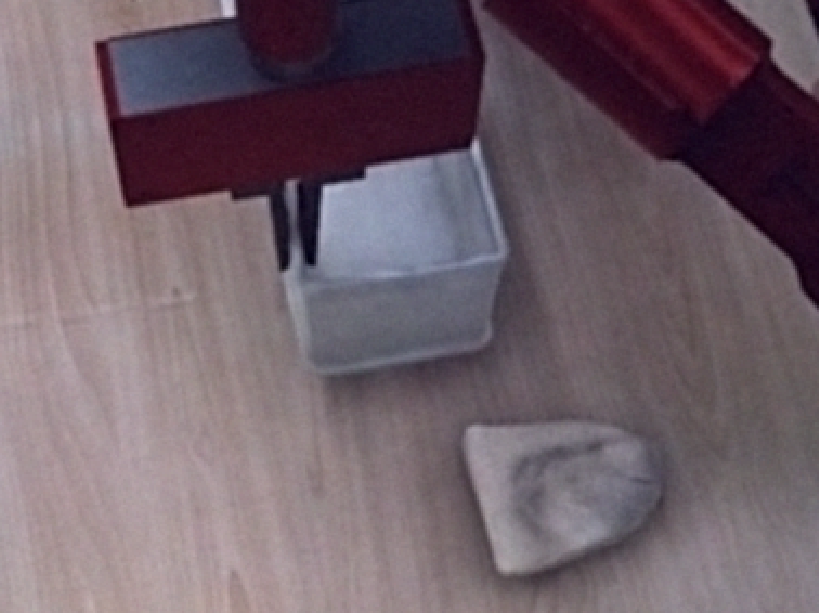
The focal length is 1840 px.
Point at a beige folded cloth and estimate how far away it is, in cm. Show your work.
Position in the image: (538, 523)
Edges: (480, 506), (658, 454)
Apparent size = √((658 − 480)² + (506 − 454)²) = 185 px
Physical size ≈ 10.2 cm
Depth = focal length × physical size / apparent size = 1840 × 10.2 / 185 = 101.4 cm
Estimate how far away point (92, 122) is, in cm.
112.8
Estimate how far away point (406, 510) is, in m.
1.01
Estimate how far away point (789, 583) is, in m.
0.98
